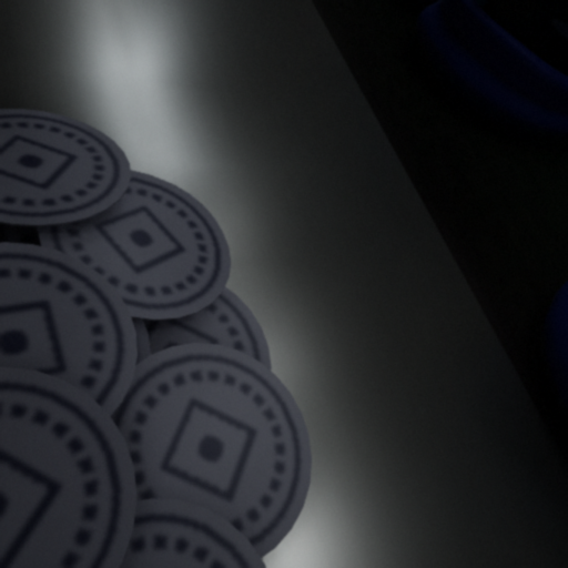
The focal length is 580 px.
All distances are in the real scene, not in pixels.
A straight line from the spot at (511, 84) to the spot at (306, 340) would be 185 millimetres long.
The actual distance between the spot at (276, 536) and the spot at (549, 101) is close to 247 millimetres.
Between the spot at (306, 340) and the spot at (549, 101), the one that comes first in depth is the spot at (306, 340).
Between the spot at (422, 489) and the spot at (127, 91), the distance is 158 millimetres.
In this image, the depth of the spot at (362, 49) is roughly 291 millimetres.
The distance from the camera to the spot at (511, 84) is 278 millimetres.
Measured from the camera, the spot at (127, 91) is 201 millimetres away.
